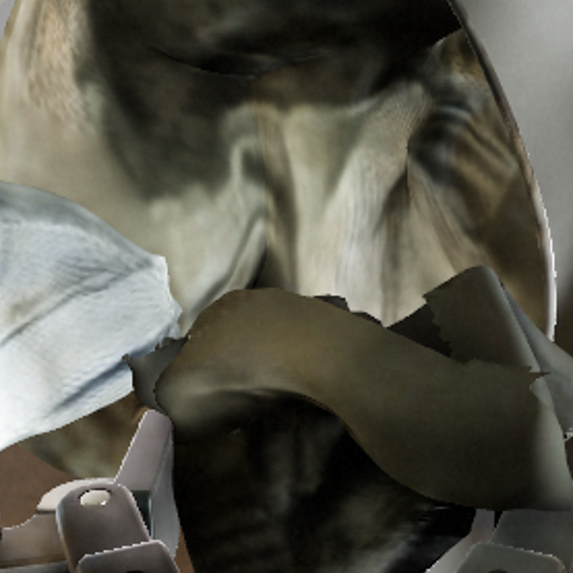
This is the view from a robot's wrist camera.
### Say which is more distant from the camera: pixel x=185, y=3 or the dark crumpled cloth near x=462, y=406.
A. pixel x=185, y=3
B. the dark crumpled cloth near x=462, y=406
A

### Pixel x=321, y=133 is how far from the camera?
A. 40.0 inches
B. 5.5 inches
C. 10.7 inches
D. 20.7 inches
D

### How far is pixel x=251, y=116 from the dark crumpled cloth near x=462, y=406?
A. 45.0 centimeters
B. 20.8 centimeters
A

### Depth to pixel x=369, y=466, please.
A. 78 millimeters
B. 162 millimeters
B

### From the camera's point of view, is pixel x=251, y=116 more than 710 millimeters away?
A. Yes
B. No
B

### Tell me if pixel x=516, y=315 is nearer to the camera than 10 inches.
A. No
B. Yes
B

